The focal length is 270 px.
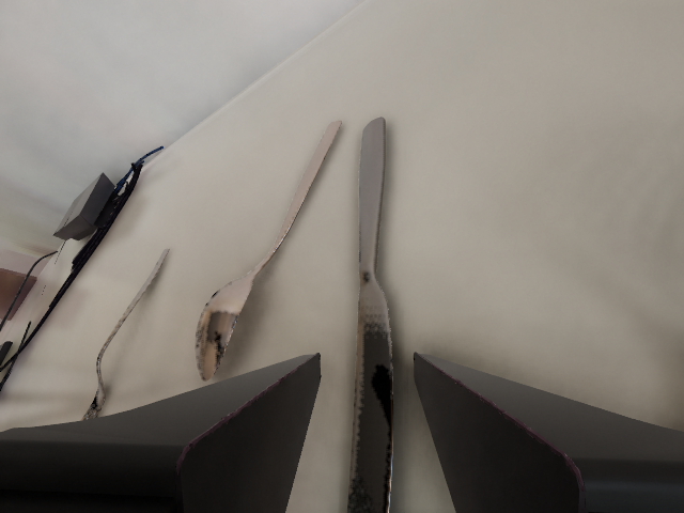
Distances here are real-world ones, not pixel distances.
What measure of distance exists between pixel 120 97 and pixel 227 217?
16.49 inches

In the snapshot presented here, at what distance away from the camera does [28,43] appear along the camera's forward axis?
404 millimetres

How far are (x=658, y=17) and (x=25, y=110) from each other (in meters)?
0.89

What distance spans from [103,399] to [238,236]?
0.672 feet

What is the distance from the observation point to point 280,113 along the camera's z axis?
0.29m

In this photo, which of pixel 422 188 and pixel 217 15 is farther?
pixel 217 15

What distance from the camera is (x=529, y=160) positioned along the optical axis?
117 mm

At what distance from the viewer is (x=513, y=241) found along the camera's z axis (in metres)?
0.11

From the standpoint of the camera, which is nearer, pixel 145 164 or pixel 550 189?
pixel 550 189

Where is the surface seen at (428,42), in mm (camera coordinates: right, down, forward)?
(62, -154, 193)

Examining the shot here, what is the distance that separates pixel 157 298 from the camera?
282 mm

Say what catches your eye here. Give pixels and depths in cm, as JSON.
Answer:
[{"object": "black power supply box", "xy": [94, 210], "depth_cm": 58.6}, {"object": "silver knife", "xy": [366, 457], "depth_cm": 10.2}, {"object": "cables", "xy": [82, 257], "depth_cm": 56.5}]

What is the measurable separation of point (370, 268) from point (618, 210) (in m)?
0.09

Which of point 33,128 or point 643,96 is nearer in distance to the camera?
point 643,96

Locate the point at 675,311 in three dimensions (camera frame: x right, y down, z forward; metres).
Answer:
(0.094, 0.015, 0.076)

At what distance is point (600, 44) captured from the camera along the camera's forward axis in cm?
12.0

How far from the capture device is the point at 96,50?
1.308 feet

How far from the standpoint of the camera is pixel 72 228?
24.86 inches
